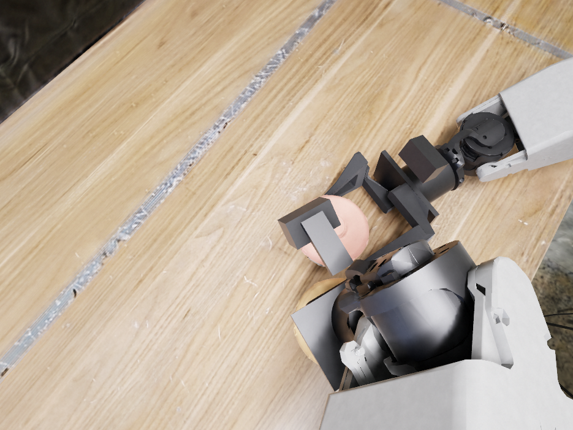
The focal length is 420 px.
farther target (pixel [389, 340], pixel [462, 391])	pixel [389, 340]
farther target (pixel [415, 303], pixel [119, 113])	pixel [119, 113]
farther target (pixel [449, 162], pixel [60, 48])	pixel [60, 48]
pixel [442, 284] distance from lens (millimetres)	191
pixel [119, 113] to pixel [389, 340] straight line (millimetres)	559
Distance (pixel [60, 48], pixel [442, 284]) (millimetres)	668
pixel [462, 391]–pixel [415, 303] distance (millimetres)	54
